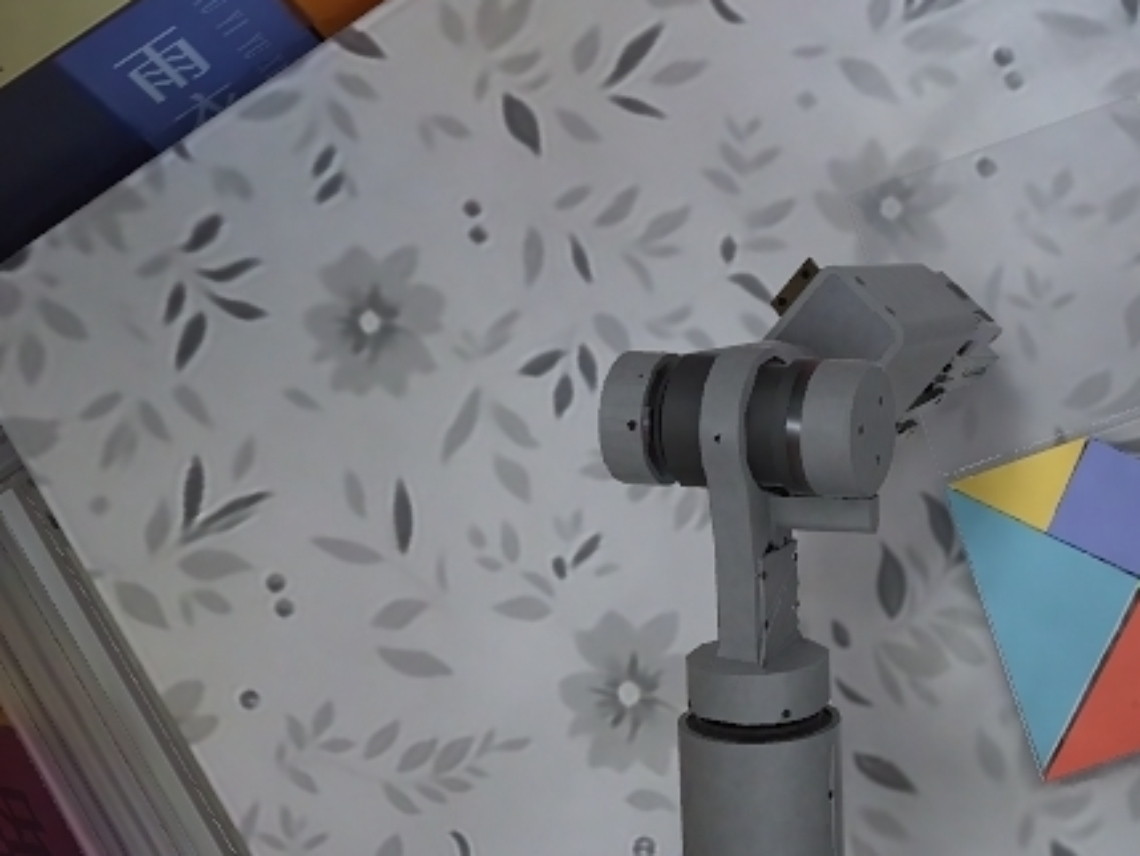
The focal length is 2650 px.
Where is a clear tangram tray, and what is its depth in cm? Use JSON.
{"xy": [1050, 211], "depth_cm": 123.9}
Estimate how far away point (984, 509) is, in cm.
120.8
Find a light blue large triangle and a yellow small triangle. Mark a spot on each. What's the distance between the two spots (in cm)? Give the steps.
Light blue large triangle: pixel (1048, 599), depth ≈ 119.5 cm
Yellow small triangle: pixel (1019, 490), depth ≈ 120.8 cm
Offset across the image ≈ 5.1 cm
Depth offset = 120.8 − 119.5 = 1.3 cm
Distance = √(offset across the image² + depth offset²) = √(5.1² + 1.3²) = 5.3 cm
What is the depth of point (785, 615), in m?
0.91
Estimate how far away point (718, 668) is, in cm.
89.9
